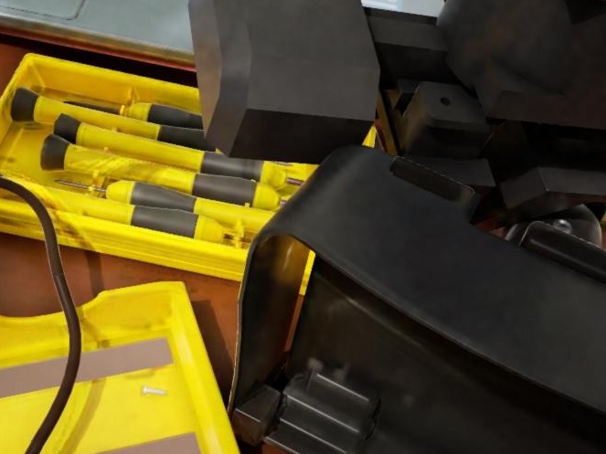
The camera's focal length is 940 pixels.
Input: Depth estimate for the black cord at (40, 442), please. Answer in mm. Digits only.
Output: 251
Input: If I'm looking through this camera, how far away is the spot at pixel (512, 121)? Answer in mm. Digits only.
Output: 292
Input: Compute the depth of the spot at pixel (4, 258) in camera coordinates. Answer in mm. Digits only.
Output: 311
